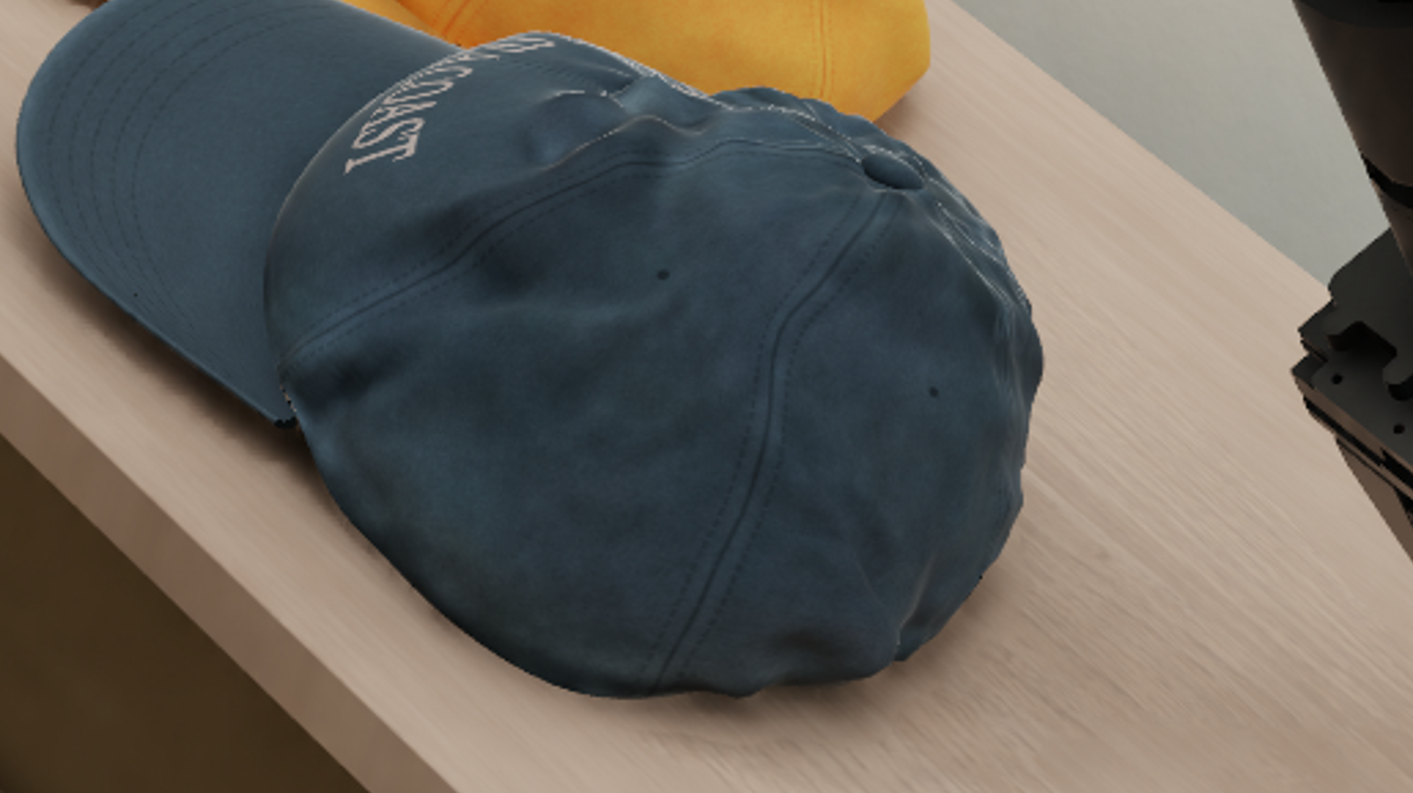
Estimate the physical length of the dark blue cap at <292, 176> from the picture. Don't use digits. Two hundred twenty-two millimetres
